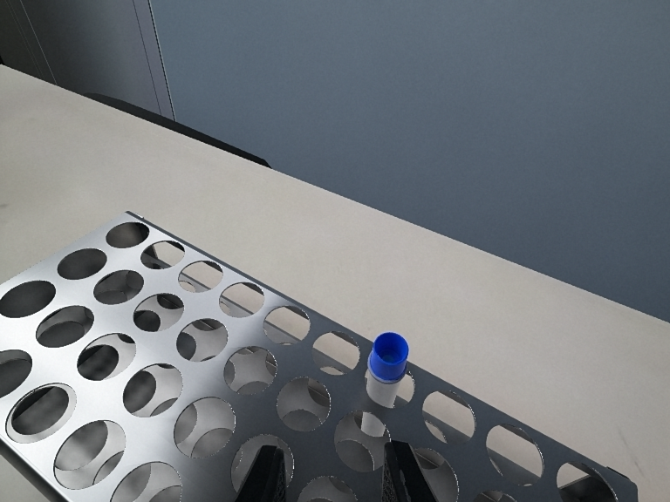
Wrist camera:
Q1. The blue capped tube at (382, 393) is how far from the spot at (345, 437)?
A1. Close to 4.7 centimeters.

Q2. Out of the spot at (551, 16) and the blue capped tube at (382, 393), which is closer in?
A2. The blue capped tube at (382, 393) is closest.

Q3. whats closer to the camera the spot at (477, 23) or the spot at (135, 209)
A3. It's the spot at (135, 209).

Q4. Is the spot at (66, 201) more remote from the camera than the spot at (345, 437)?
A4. yes

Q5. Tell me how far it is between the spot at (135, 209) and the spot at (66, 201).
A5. Close to 6.4 centimeters.

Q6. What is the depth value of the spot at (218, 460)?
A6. Looks like 12.4 centimeters.

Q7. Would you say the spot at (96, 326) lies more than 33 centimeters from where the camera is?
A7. no

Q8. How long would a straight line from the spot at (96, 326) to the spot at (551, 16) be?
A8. They're about 57.2 centimeters apart.

